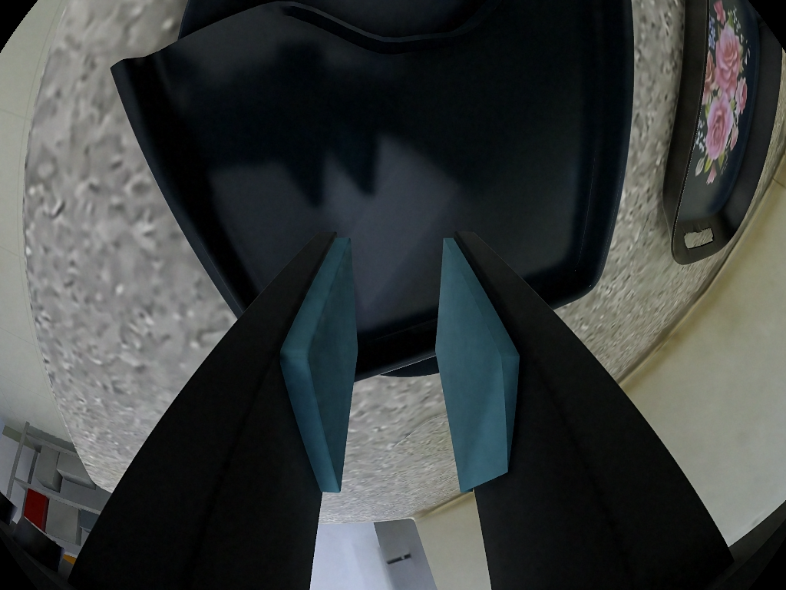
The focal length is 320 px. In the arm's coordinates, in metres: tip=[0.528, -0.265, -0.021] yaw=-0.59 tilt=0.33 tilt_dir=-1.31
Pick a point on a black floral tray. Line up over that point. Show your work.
Black floral tray: at (702, 180)
Spot straight below the gripper: (360, 213)
Gap right in the image ≈ 0.277 m
Gap up in the image ≈ 0.017 m
Image right, in the arm's axes = (cos(yaw), sin(yaw)) = (cos(-0.59), sin(-0.59)) = (0.831, -0.556)
Image up, in the arm's axes = (-sin(yaw), cos(yaw)) = (0.556, 0.831)
Move = gap right * image right + gap up * image up = 0.277 * (0.831, -0.556) + 0.017 * (0.556, 0.831) = (0.240, -0.140) m
New position = tip + move = (0.528, -0.265) + (0.240, -0.140) = (0.768, -0.405) m
Length of the move = sqrt(0.240^2 + (-0.140)^2) = 0.278 m
Lined up already (within 0.02 m)? 0.278 >= 0.02, so no
